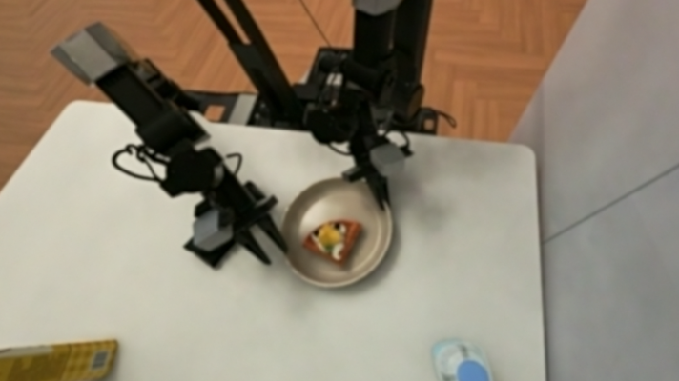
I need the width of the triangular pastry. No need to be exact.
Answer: about 7 cm
